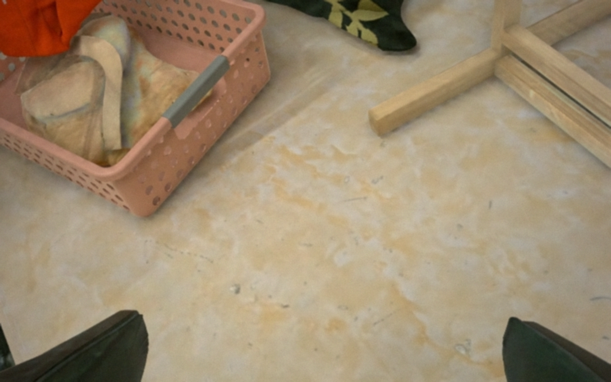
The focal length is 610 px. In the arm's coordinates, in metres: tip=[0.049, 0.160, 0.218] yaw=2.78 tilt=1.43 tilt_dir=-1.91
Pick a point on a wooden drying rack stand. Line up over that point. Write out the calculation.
Wooden drying rack stand: at (593, 133)
Spot straight below the gripper: below the picture
Gap right in the picture: about 0.169 m
Gap up in the picture: about 0.263 m
Picture right, in the arm's axes = (cos(yaw), sin(yaw)) = (cos(2.78), sin(2.78)) = (-0.935, 0.354)
Picture up, in the arm's axes = (-sin(yaw), cos(yaw)) = (-0.354, -0.935)
Move = gap right * picture right + gap up * picture up = 0.169 * (-0.935, 0.354) + 0.263 * (-0.354, -0.935) = (-0.251, -0.186) m
New position = tip + move = (0.049, 0.160) + (-0.251, -0.186) = (-0.202, -0.026) m
Distance to move = sqrt((-0.251)^2 + (-0.186)^2) = 0.312 m
Lined up before the move (within 0.02 m)? 0.312 >= 0.02, so no
